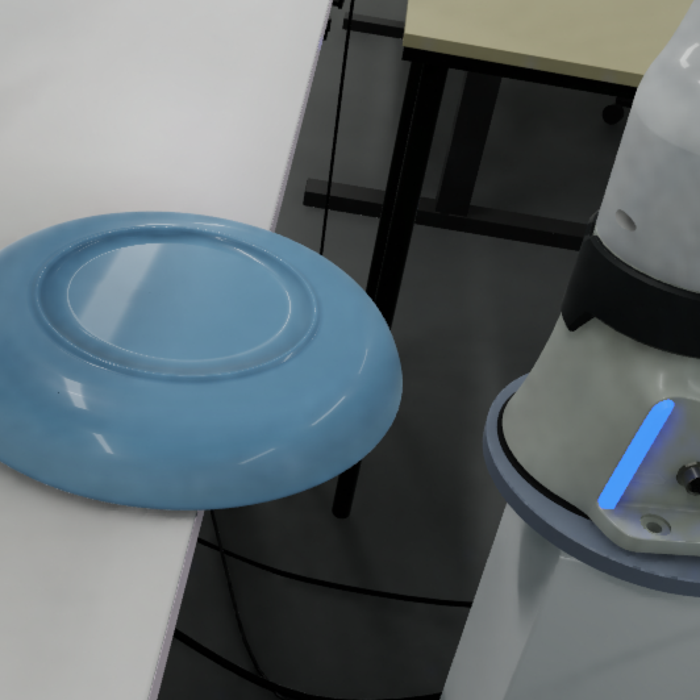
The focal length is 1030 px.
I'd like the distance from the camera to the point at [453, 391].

1.782 m.

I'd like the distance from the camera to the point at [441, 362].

1.850 m.

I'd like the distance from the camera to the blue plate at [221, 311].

0.420 m.

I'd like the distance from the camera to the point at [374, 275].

1.704 m.

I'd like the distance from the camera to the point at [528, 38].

1.115 m.

